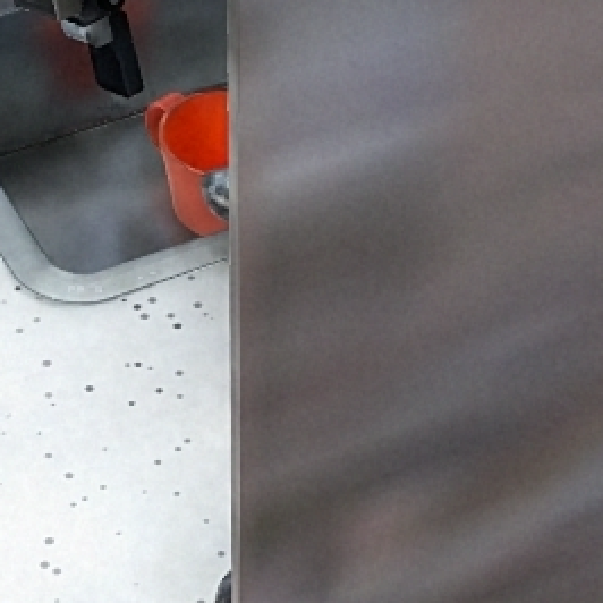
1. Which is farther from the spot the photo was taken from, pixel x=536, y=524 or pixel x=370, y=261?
pixel x=536, y=524
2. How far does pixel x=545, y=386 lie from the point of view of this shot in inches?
23.5 inches
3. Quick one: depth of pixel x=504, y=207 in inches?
21.1 inches
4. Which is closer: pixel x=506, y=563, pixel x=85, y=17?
pixel x=506, y=563
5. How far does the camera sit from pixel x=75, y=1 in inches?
30.6 inches
